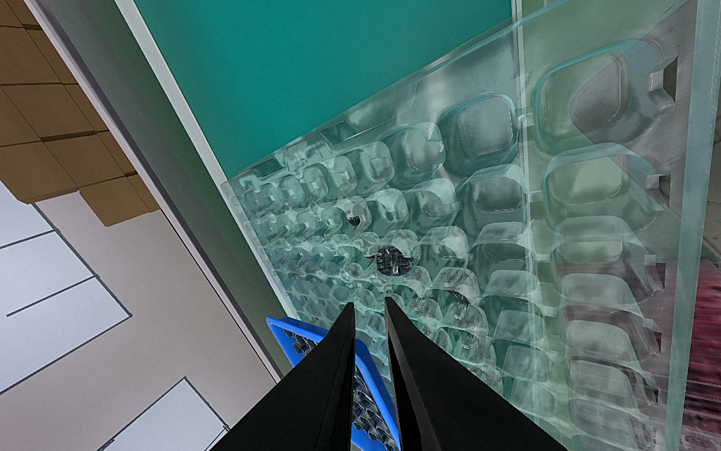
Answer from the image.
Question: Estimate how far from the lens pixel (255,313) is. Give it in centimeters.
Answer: 57.1 centimeters

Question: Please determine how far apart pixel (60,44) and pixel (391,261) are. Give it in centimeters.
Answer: 70.5 centimeters

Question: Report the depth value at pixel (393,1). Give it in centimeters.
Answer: 10.7 centimeters

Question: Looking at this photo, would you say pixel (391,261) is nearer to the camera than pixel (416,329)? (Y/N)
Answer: N

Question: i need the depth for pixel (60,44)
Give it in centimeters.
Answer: 41.1 centimeters

